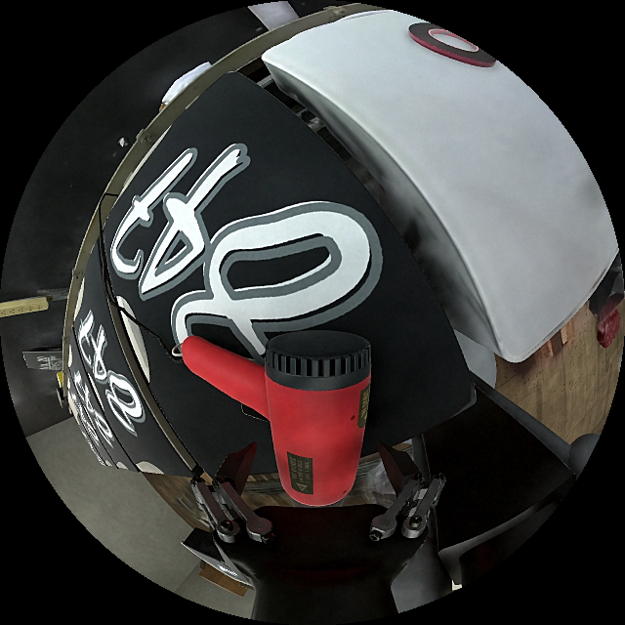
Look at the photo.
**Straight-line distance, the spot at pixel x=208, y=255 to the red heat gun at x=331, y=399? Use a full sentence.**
The distance of the spot at pixel x=208, y=255 from the red heat gun at x=331, y=399 is about 19.1 centimeters.

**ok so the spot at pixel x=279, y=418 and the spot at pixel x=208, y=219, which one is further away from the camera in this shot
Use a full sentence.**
Between the spot at pixel x=279, y=418 and the spot at pixel x=208, y=219, the object deeper in the scene is the spot at pixel x=208, y=219.

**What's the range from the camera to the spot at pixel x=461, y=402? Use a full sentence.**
The spot at pixel x=461, y=402 is at a depth of 15.9 centimeters.

